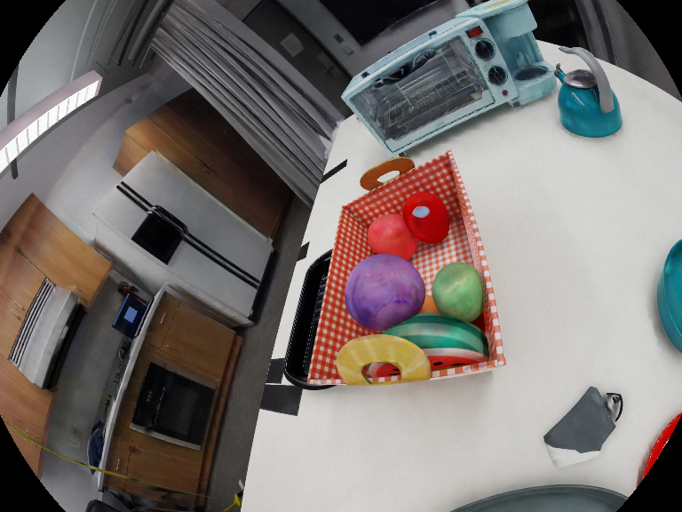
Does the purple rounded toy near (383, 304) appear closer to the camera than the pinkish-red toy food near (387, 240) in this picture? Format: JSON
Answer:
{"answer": true}
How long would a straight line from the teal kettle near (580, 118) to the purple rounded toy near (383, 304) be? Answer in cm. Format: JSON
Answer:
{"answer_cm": 40.5}
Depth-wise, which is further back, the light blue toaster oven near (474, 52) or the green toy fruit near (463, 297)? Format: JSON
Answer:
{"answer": "light blue toaster oven"}
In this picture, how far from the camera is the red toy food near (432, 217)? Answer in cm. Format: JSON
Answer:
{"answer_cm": 29.8}
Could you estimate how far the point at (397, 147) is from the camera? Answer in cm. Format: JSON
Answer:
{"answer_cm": 50.9}
